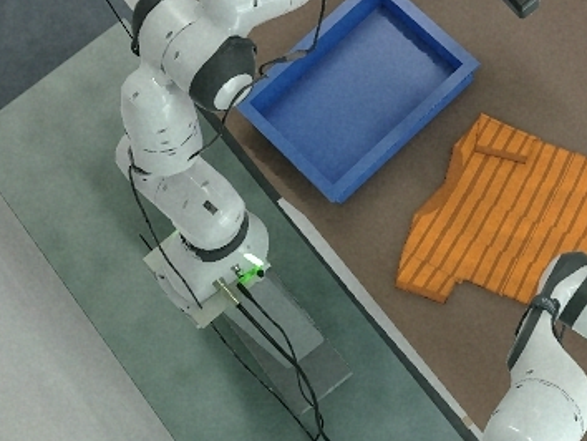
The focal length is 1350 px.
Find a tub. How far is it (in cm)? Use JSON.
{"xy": [358, 60], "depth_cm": 254.6}
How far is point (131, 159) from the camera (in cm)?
216.1
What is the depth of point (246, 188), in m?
3.318
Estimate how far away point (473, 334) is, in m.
2.342
